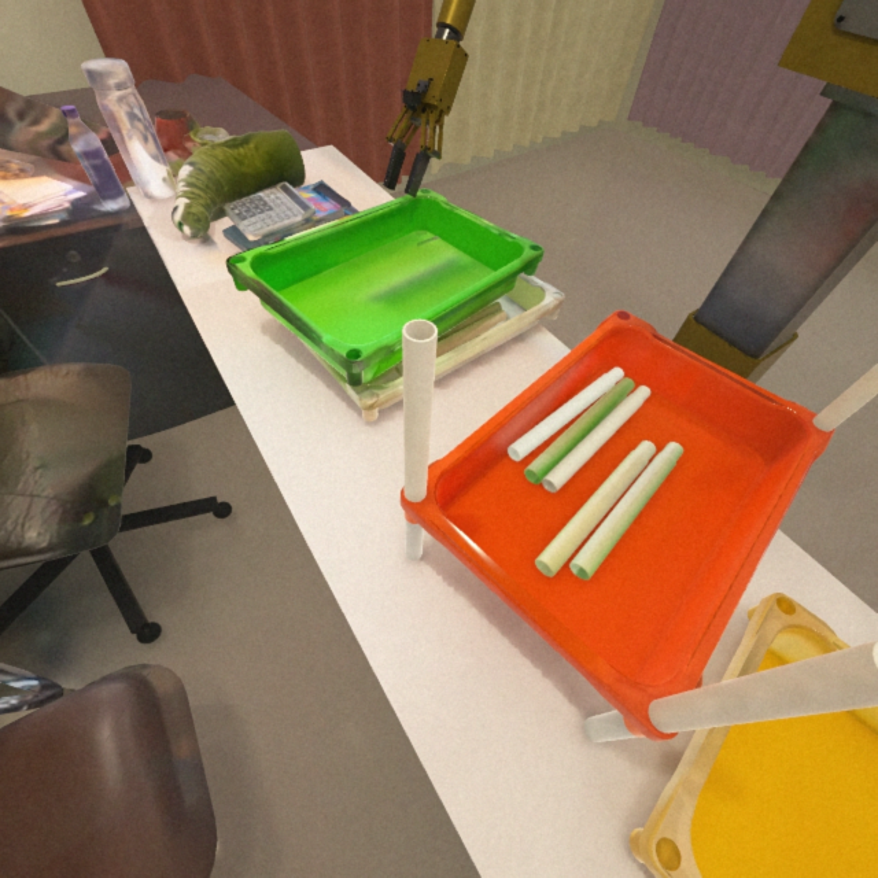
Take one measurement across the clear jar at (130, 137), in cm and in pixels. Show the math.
Real size ≈ 8.5 cm
Opposite edges: (116, 144), (153, 128)
Size in the image = √((153 - 116)² + (144 - 128)²) = 40 px
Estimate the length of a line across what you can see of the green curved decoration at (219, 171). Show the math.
Real size ≈ 29.8 cm
Opposite edges: (177, 193), (292, 135)
Size in the image = √((292 - 177)² + (193 - 135)²) = 129 px
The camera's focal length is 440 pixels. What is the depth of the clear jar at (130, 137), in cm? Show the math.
Depth = focal length · real size / size in the image = 440 · 8.5 / 40 = 93.5 cm
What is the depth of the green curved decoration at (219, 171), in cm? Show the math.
Depth = focal length · real size / size in the image = 440 · 29.8 / 129 = 101.6 cm
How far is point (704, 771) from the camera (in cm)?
38.6
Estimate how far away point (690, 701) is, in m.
0.291
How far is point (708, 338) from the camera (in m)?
0.855
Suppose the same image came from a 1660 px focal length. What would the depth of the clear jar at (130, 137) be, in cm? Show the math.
Depth = focal length · real size / size in the image = 1660 · 8.5 / 40 = 352.8 cm
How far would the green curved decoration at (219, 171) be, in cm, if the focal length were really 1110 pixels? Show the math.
Depth = focal length · real size / size in the image = 1110 · 29.8 / 129 = 256.4 cm
